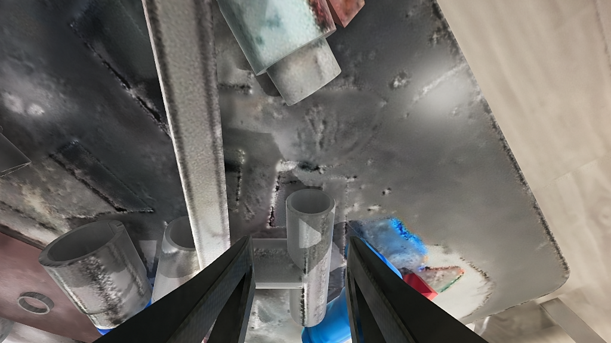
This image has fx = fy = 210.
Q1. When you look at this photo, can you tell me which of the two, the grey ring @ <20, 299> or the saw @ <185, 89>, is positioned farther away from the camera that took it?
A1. grey ring

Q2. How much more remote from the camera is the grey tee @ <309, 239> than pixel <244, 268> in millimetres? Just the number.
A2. 21

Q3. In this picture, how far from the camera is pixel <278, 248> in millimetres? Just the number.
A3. 115

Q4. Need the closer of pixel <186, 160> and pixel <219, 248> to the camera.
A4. pixel <186, 160>

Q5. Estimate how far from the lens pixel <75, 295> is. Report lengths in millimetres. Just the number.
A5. 106

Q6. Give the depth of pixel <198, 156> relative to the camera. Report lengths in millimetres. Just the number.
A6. 78

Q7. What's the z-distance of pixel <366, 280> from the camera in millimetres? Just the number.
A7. 64

